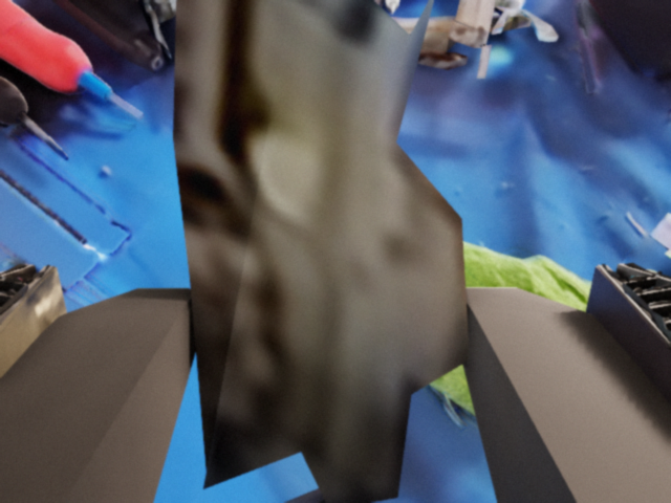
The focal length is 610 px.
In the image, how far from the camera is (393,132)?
84 mm

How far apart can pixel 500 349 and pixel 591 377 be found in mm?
11

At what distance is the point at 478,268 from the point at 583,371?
0.163 m

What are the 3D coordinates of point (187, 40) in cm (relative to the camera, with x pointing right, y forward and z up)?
(-2.0, 8.4, 2.9)

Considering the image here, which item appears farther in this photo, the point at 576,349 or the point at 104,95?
the point at 104,95

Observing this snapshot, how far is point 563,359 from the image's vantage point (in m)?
0.070

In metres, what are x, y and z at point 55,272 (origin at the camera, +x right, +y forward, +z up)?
(-0.037, 0.081, -0.003)

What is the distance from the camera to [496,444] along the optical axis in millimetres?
71

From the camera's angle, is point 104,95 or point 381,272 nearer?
point 381,272

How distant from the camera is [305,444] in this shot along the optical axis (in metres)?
0.087

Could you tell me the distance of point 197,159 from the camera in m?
0.085

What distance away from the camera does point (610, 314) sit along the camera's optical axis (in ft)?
0.249

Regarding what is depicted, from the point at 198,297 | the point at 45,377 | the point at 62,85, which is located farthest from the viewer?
the point at 62,85

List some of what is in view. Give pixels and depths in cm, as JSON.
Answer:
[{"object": "red screwdriver", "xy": [45, 66], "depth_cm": 29.1}]

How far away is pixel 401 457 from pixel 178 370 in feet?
0.110

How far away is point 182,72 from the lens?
0.085 m

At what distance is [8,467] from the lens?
5.1cm

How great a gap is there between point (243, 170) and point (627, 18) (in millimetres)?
310
